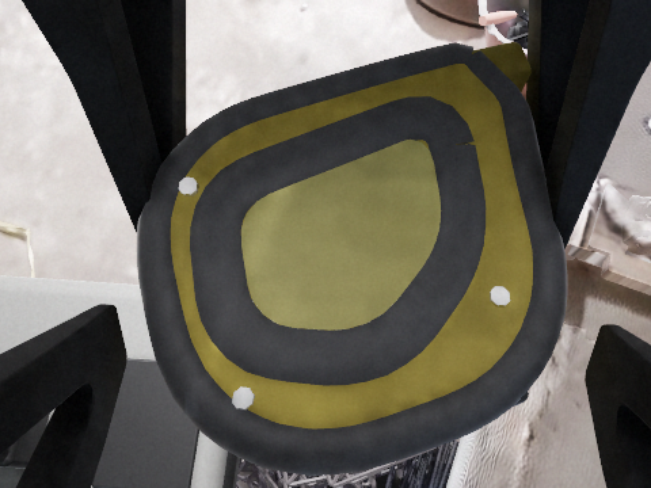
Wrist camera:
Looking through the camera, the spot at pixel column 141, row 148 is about 4 inches away.
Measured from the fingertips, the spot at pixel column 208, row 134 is 2 inches away.
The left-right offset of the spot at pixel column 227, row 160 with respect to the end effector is 1 inch to the left.
